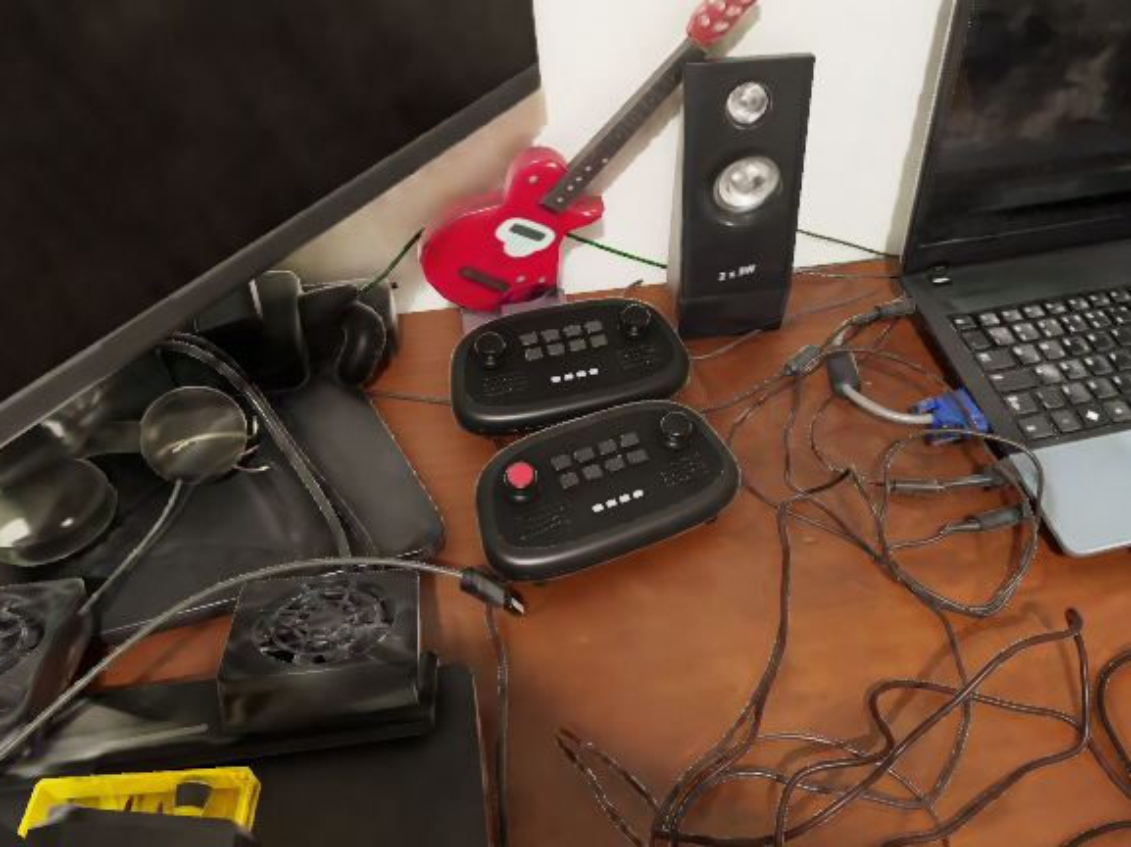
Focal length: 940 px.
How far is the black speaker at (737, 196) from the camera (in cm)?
64.4
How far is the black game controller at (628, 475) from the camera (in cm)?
53.9
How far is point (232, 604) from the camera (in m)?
0.50
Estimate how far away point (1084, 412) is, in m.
0.60
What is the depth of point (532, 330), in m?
0.60
